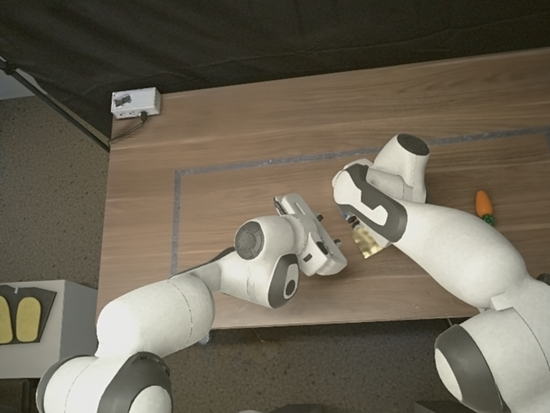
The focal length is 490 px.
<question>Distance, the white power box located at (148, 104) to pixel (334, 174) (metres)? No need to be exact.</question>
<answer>0.6m</answer>
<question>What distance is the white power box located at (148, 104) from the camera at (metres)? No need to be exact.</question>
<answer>1.5m</answer>
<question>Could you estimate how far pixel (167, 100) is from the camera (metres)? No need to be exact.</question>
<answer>1.6m</answer>
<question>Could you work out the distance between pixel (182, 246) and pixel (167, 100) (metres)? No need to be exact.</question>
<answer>0.5m</answer>
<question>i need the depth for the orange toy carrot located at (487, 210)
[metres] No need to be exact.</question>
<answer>1.2m</answer>
